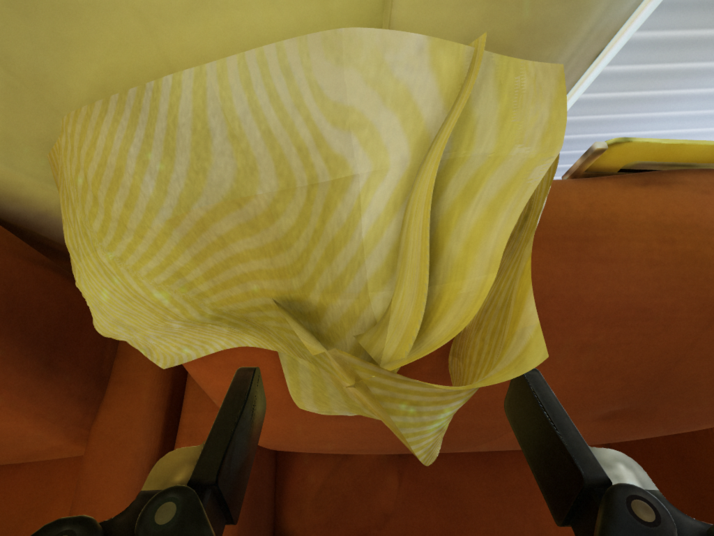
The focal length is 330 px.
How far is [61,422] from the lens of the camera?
345 millimetres

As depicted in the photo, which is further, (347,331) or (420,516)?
(420,516)

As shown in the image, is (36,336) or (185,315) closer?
(185,315)

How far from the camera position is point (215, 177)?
0.441ft

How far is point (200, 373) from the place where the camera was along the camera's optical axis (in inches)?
9.87

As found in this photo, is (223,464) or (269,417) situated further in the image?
(269,417)

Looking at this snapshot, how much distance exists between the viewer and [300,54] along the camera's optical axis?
0.365ft

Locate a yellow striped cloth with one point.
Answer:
(289, 204)

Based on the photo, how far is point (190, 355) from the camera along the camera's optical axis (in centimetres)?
21.8

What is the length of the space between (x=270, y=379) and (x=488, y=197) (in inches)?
8.57

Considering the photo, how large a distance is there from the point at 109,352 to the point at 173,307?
1.035 feet

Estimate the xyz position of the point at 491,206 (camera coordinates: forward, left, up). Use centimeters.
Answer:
(9.4, -3.9, 1.8)

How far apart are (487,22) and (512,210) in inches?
4.58

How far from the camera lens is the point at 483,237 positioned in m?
0.092

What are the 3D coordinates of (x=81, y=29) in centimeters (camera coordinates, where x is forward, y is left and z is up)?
(15.5, 13.1, 11.3)

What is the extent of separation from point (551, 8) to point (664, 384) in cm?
29.3

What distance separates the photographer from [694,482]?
41.8cm

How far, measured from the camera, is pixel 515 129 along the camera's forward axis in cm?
10.7
